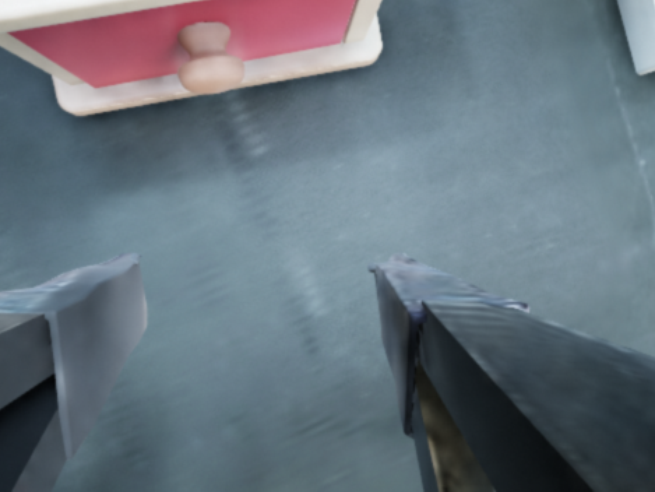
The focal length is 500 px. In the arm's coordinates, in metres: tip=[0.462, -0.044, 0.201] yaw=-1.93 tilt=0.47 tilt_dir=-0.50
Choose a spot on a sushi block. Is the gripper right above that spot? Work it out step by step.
Sushi block: at (652, 30)
Where the gripper would land: (274, 238)
Offset right in the image ≈ 0.179 m
Offset up in the image ≈ 0.099 m
Image right, in the arm's axes = (cos(yaw), sin(yaw)) = (cos(-1.93), sin(-1.93)) = (-0.352, -0.936)
Image up, in the arm's axes = (-sin(yaw), cos(yaw)) = (0.936, -0.352)
Move = offset right · image right + offset up · image up = 0.179 · (-0.352, -0.936) + 0.099 · (0.936, -0.352) = (0.030, -0.202) m
New position = tip + move = (0.462, -0.044) + (0.030, -0.202) = (0.492, -0.246) m
Length of the move = √(0.030² + (-0.202)²) = 0.204 m
Lined up (within 0.02 m)? 0.204 ≥ 0.02, so no
